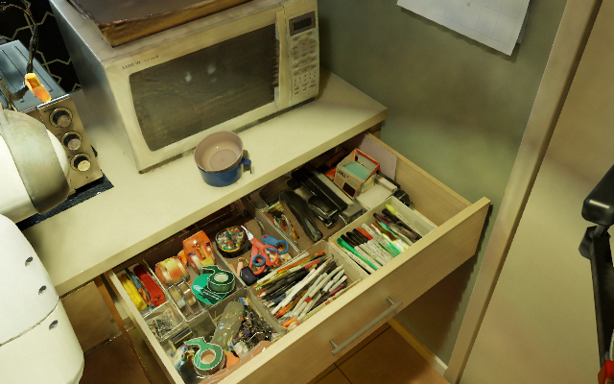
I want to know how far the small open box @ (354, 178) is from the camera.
1.4 metres
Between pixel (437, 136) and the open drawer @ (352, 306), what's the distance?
0.5 metres
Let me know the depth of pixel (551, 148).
1.1 metres
